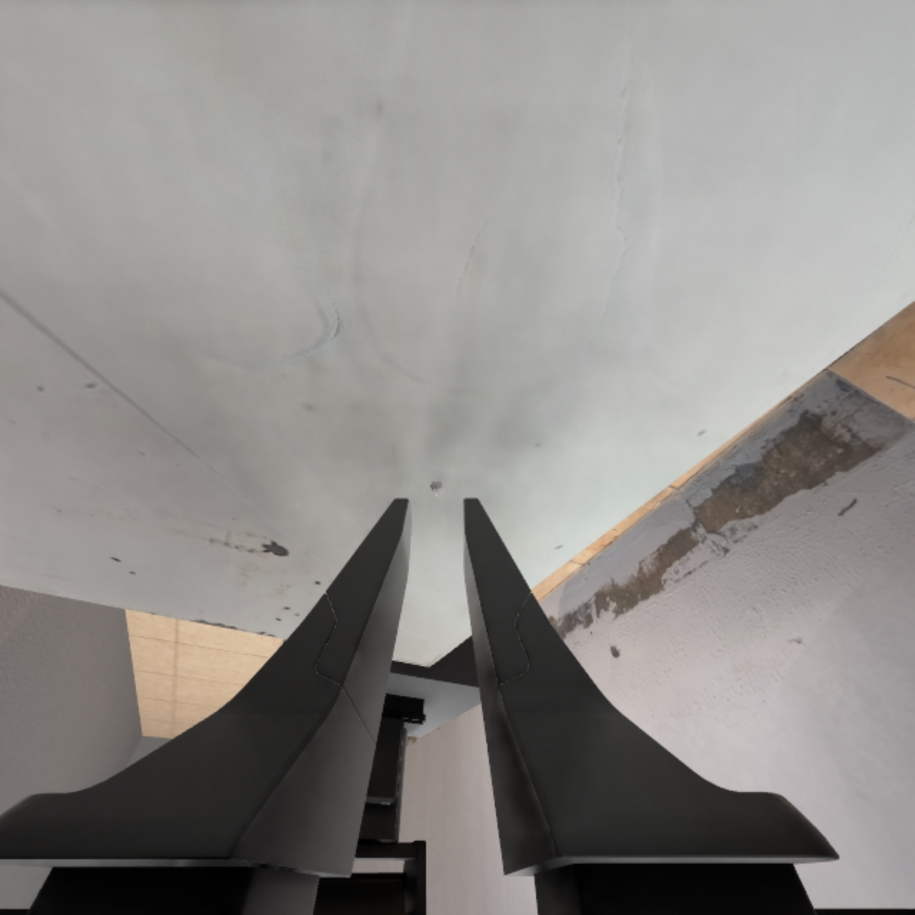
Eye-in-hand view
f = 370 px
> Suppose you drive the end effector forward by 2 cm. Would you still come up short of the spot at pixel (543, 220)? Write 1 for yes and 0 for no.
0
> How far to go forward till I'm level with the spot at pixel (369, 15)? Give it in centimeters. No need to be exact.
1 cm
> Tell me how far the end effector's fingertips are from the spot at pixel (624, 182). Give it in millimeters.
84 mm
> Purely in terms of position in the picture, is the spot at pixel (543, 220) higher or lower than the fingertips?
higher
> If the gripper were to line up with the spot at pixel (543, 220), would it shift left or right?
right
